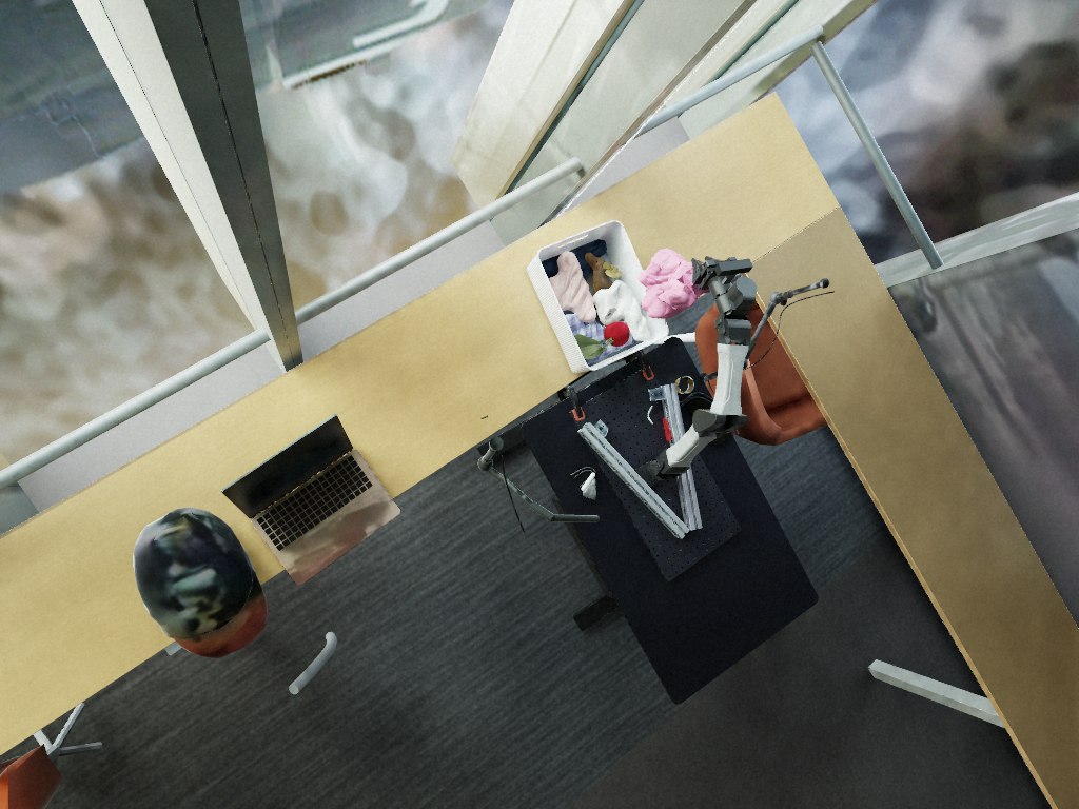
(1) distance from camera to the white cloth at (609, 296)? Tell me briefly.
Solution: Somewhere near 224cm.
(2) Tell me how wide the laptop is. Tell me briefly.
Solution: About 34cm, judging by the image.
